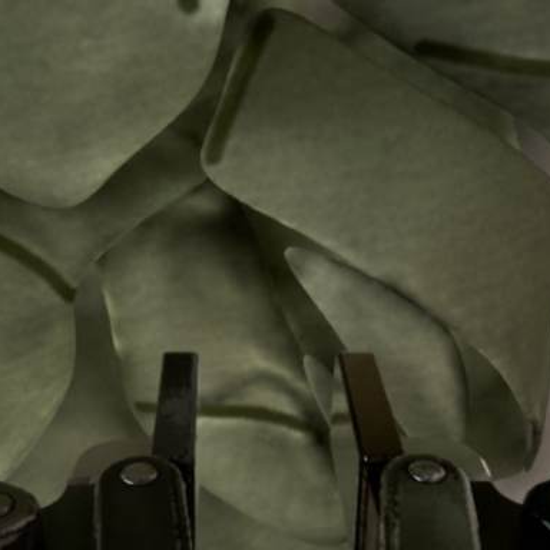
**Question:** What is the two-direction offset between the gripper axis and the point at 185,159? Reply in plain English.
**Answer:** Go 17mm to the left and 37mm up.

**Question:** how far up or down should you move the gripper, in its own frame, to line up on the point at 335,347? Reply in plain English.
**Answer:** Move the gripper 23mm down.

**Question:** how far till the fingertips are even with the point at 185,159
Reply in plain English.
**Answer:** About 42mm.

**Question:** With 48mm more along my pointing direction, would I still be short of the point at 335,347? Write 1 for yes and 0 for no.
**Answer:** 1

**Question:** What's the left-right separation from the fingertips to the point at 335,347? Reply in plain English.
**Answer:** Should be 23mm to the right.

